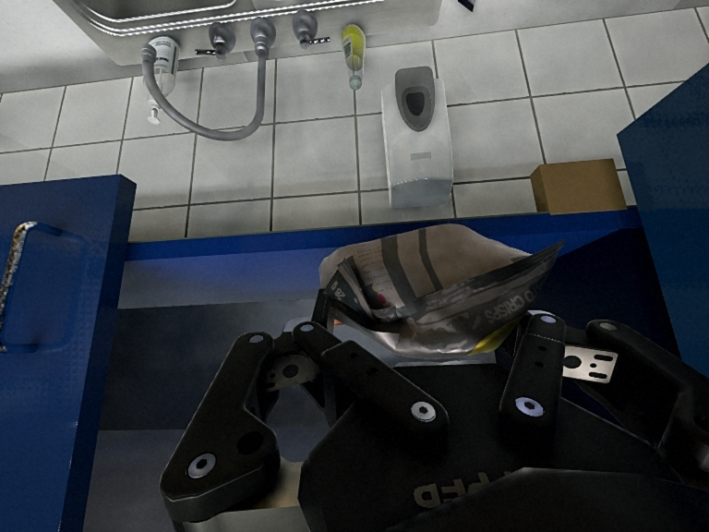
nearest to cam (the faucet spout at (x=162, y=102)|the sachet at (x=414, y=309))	The sachet.
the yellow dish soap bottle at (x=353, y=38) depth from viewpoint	67.4 centimetres.
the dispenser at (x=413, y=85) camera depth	57.6 centimetres.
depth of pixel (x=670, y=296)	20.0 centimetres.
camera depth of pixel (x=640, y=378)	9.1 centimetres.
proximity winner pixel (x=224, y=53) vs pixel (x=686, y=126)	Pixel (x=686, y=126).
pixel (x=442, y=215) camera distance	62.2 centimetres.
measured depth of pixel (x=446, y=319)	12.6 centimetres.
